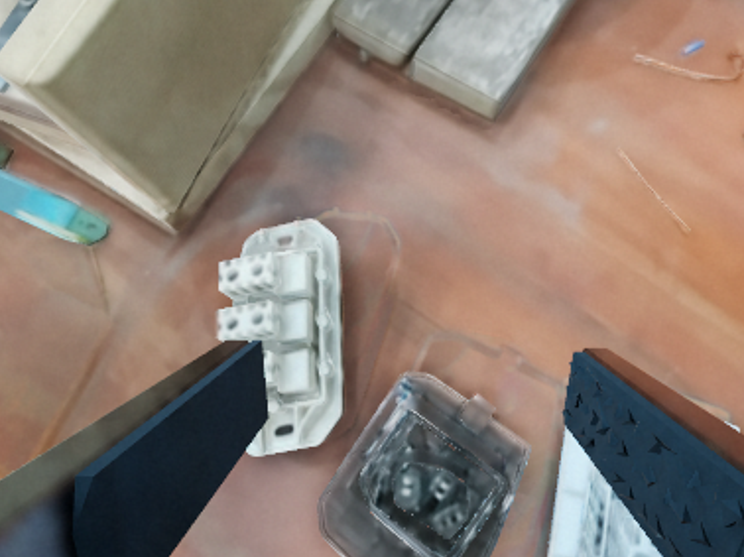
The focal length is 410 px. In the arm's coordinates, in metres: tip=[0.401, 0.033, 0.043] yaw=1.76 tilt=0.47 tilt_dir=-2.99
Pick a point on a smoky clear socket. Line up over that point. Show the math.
Smoky clear socket: pixel (394, 491)
Where the gripper would land: (406, 398)
Gap right in the image ≈ -0.005 m
Gap up in the image ≈ -0.035 m
Image right, in the arm's axes = (cos(yaw), sin(yaw)) = (cos(1.76), sin(1.76)) = (-0.188, 0.982)
Image up, in the arm's axes = (-sin(yaw), cos(yaw)) = (-0.982, -0.188)
Move = gap right × image right + gap up × image up = -0.005 × (-0.188, 0.982) + (-0.035) × (-0.982, -0.188) = (0.035, 0.002) m
Target = tip + move = (0.401, 0.033) + (0.035, 0.002) = (0.436, 0.035) m
Distance to move = √(0.035² + 0.002²) = 0.035 m
Lined up before the move (within 0.02 m)? 0.035 ≥ 0.02, so no
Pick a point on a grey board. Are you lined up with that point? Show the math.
Grey board: pixel (516, 12)
Where the gripper would land: (406, 398)
Gap right in the image ≈ 0.050 m
Gap up in the image ≈ 0.193 m
Image right, in the arm's axes = (cos(yaw), sin(yaw)) = (cos(1.76), sin(1.76)) = (-0.188, 0.982)
Image up, in the arm's axes = (-sin(yaw), cos(yaw)) = (-0.982, -0.188)
Move = gap right × image right + gap up × image up = 0.050 × (-0.188, 0.982) + 0.193 × (-0.982, -0.188) = (-0.199, 0.013) m
Target = tip + move = (0.401, 0.033) + (-0.199, 0.013) = (0.202, 0.046) m
Distance to move = √((-0.199)² + 0.013²) = 0.199 m
Lined up (within 0.02 m)? 0.199 ≥ 0.02, so no
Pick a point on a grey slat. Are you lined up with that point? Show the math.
Grey slat: pixel (418, 6)
Where the gripper would land: (406, 398)
Gap right in the image ≈ 0.001 m
Gap up in the image ≈ 0.195 m
Image right, in the arm's axes = (cos(yaw), sin(yaw)) = (cos(1.76), sin(1.76)) = (-0.188, 0.982)
Image up, in the arm's axes = (-sin(yaw), cos(yaw)) = (-0.982, -0.188)
Move = gap right × image right + gap up × image up = 0.001 × (-0.188, 0.982) + 0.195 × (-0.982, -0.188) = (-0.192, -0.036) m
Target = tip + move = (0.401, 0.033) + (-0.192, -0.036) = (0.209, -0.003) m
Distance to move = √((-0.192)² + (-0.036)²) = 0.195 m
Lined up (within 0.02 m)? 0.195 ≥ 0.02, so no
